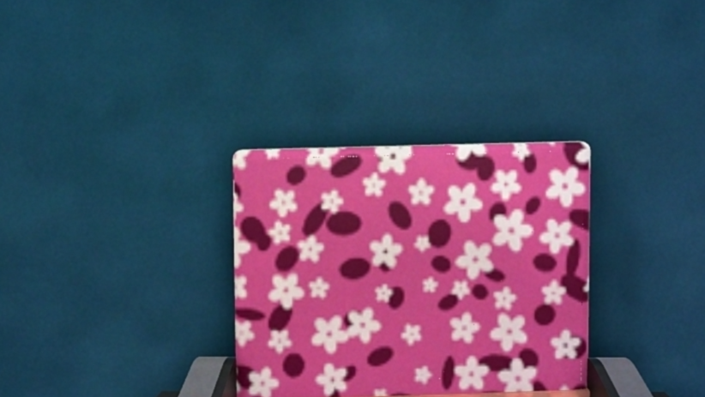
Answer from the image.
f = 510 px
Prompt: What's the as-the-crow-flies distance from the surface at (x=688, y=189) to the surface at (x=233, y=106)? Use a full sentence.
Response: The segment joining the surface at (x=688, y=189) and the surface at (x=233, y=106) has a length of 90 mm.

Prompt: What distance is there between the surface at (x=399, y=373) and the surface at (x=551, y=351)? Use a full sentence.
Response: distance from the surface at (x=399, y=373) to the surface at (x=551, y=351) is roughly 25 mm

Prompt: From this vantage point, how far off is the surface at (x=218, y=259)? Use a full sentence.
Response: The z-distance from the camera to the surface at (x=218, y=259) is 101 mm.

Prompt: What is the depth value of the surface at (x=551, y=351)? Use a full sentence.
Response: From the viewpoint of this photo, the surface at (x=551, y=351) is 83 mm away.

Prompt: depth from camera for the surface at (x=399, y=373)
Use a full sentence.
Response: The camera sees the surface at (x=399, y=373) at a depth of 84 mm.

